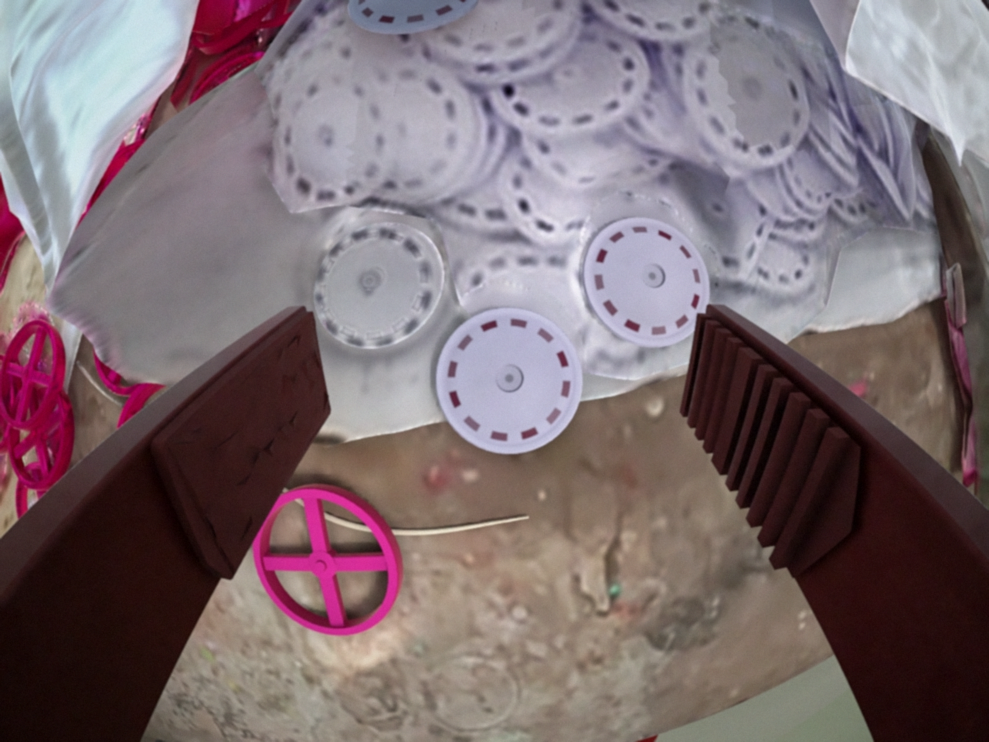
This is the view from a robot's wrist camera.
Query: wrist cam: the spot at (384, 14) above or below the jaws' center line, how far
In centimeters, please. Return JSON. Count up as positive.
Result: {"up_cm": 9.6}
Query: Is the white disc @ (513, 375) less than 6 centimetres from where the fingers end? Return JSON.
Result: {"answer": false}
Query: find the forward offset of the spot at (834, 321) from the fingertips along the tool axis
In centimeters, please. Return JSON.
Result: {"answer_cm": 8.8}
Query: Looking at the image, is the spot at (384, 14) situated on the gripper's left or right? Return JSON.
Result: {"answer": "left"}
Query: does the gripper need to shift left to line up with the spot at (834, 321)
Return JSON.
Result: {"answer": false}
Query: left/right distance from the fingertips to the spot at (943, 239)
In centimeters, please. Return JSON. Positive means right.
Result: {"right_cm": 26.5}
Query: In image space from the wrist cam, does the gripper go up or down toward the spot at (943, 239)? Return JSON.
Result: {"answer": "up"}
